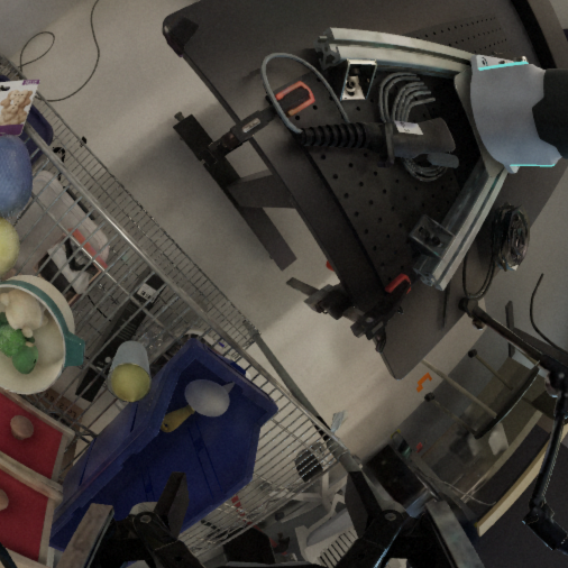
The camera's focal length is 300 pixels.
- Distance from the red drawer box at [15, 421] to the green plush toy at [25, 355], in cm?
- approx. 8.4 cm
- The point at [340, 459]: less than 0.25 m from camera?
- no
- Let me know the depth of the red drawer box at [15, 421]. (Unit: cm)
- approx. 22.7 cm
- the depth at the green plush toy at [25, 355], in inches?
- approx. 9.8 in
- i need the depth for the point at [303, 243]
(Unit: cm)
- approx. 117.0 cm
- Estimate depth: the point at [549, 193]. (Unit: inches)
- approx. 22.1 in
